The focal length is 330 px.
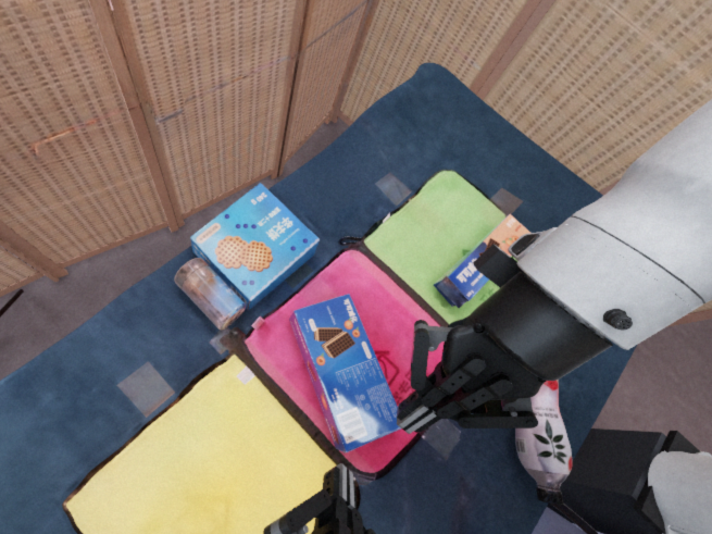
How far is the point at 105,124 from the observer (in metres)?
0.71

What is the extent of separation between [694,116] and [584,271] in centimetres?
10.5

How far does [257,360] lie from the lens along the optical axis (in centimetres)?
49.8

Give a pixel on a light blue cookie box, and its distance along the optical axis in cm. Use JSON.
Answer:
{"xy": [273, 239], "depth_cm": 54.1}

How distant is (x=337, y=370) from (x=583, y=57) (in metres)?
1.09

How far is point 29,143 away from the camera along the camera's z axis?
0.62 meters

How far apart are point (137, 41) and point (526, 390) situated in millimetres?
896

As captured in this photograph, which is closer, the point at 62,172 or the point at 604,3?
the point at 62,172

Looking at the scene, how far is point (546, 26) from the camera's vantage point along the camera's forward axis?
1.11 m

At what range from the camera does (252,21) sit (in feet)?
2.72

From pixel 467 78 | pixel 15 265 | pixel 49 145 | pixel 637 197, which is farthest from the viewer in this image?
pixel 467 78

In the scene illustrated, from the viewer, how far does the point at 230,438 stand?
1.440ft

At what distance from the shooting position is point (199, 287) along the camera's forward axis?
45.8 cm

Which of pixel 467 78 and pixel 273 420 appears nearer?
pixel 273 420

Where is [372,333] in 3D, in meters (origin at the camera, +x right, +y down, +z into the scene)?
(0.009, 0.120, 0.590)

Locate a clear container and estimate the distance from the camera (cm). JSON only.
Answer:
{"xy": [225, 302], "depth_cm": 46.2}

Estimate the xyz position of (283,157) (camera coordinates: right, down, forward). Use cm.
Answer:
(-35.4, -45.8, 141.9)

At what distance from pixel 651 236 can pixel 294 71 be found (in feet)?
3.59

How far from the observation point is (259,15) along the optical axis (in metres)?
0.83
